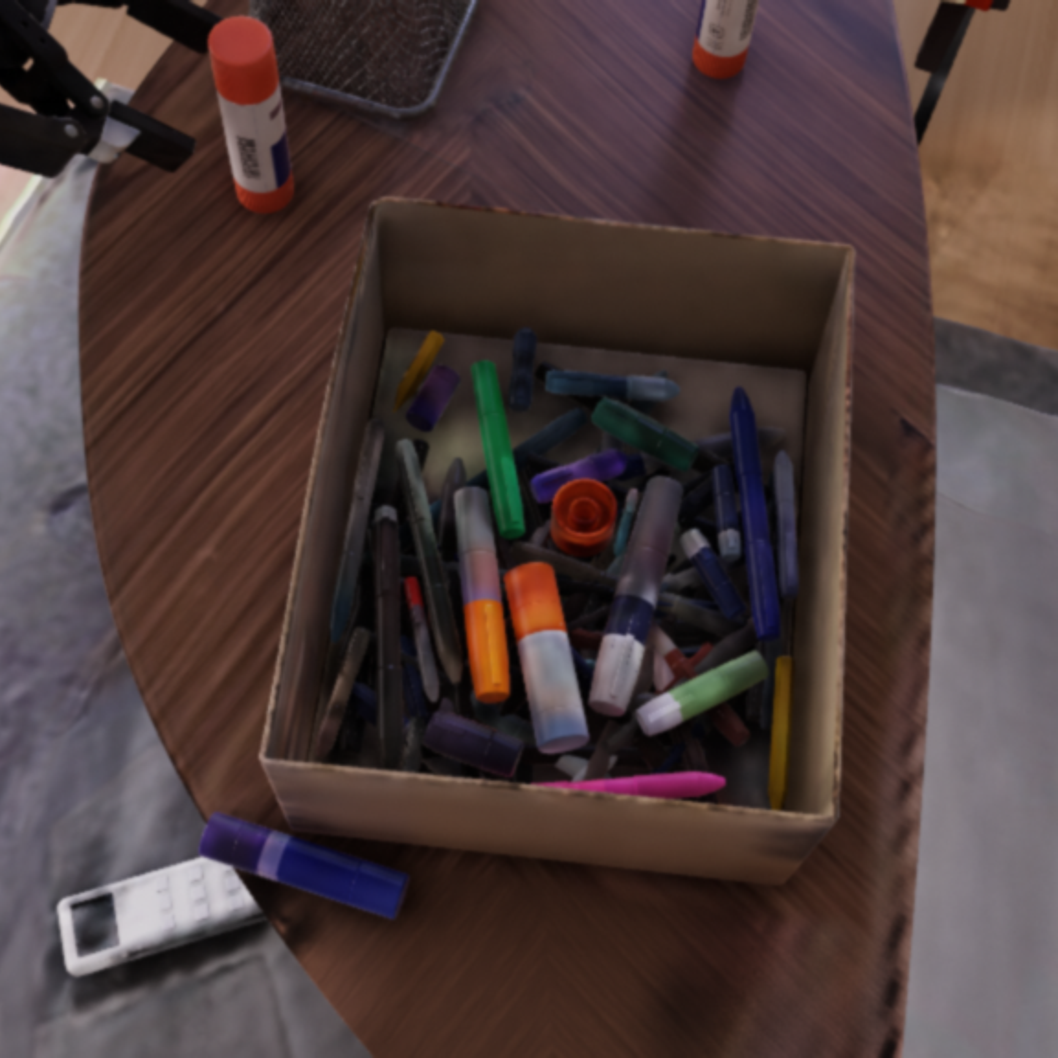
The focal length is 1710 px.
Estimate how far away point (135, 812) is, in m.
1.169
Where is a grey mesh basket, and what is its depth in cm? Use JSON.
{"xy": [326, 94], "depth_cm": 82.1}
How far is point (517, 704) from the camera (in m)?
0.672
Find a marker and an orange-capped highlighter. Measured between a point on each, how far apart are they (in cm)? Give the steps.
Marker: at (658, 533), depth ≈ 68.5 cm
Orange-capped highlighter: at (485, 562), depth ≈ 67.6 cm
Offset across the image ≈ 6.9 cm
Depth offset = 68.5 - 67.6 = 0.9 cm
Distance = sqrt(offset across the image^2 + depth offset^2) = sqrt(6.9^2 + 0.9^2) = 7.0 cm
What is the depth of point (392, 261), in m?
0.715
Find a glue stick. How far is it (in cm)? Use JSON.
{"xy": [254, 169], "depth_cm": 76.6}
